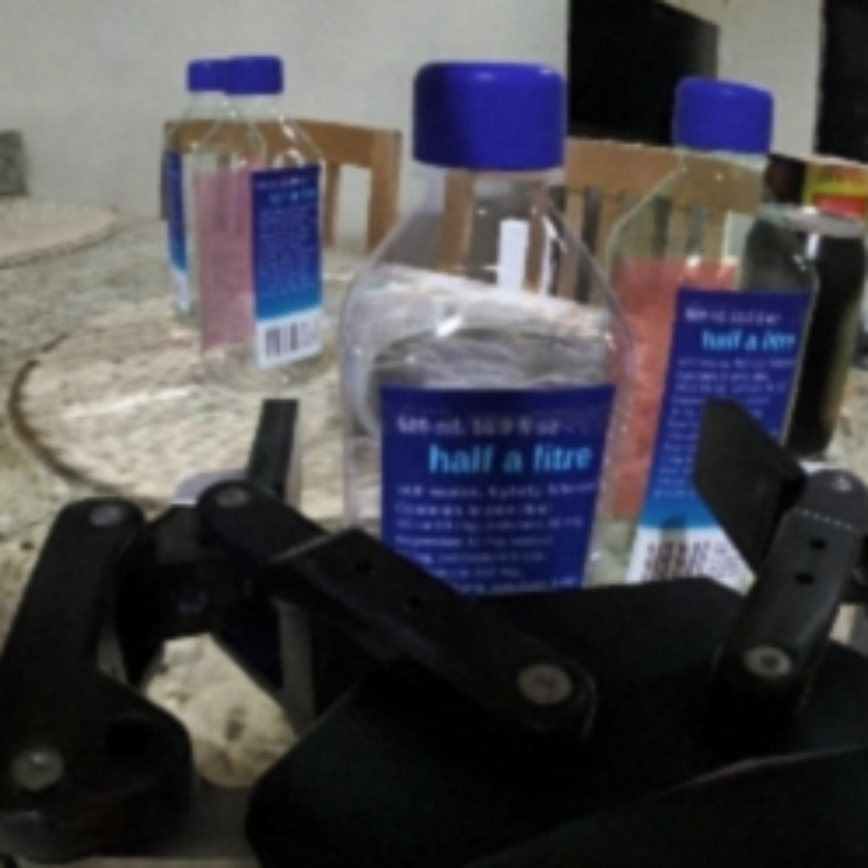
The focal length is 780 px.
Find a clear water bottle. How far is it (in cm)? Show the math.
Pixel: (250, 348)
Opposite edges: (254, 94), (259, 391)
Size in pixels = sqrt((259 - 254)**2 + (391 - 94)**2) = 297 px
Actual size ~ 15.6 cm
Depth = focal length * actual size / size in pixels = 780 * 15.6 / 297 = 41.0 cm
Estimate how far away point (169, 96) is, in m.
1.37
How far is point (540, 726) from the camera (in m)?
0.07
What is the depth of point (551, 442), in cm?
14.2
